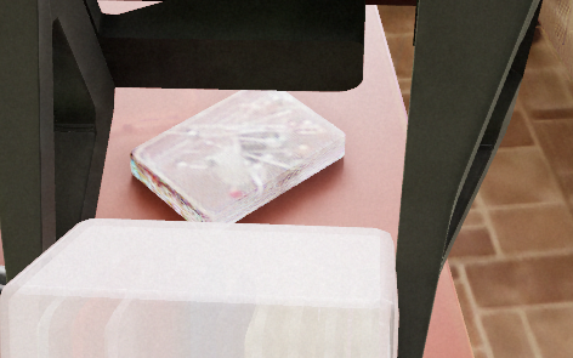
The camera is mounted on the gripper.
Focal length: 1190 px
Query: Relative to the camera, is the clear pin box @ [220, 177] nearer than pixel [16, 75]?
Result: No.
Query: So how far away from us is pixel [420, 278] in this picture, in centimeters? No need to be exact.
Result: 18 cm.
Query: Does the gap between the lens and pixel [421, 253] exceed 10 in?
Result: No.
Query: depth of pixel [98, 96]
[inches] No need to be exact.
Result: 9 in.
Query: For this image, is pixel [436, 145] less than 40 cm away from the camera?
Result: Yes.
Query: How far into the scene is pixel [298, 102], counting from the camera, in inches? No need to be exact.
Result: 21 in.
